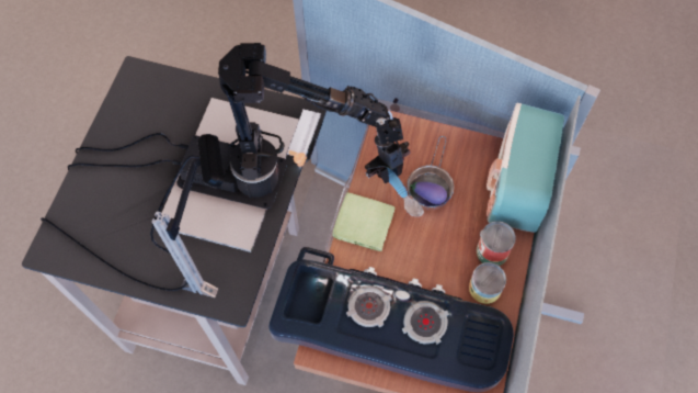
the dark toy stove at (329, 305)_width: 0.5 feet
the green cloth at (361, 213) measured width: 0.3 feet
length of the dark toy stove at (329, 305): 1.5 feet
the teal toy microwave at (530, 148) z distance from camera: 5.0 feet
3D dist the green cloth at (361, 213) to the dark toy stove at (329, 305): 0.7 feet
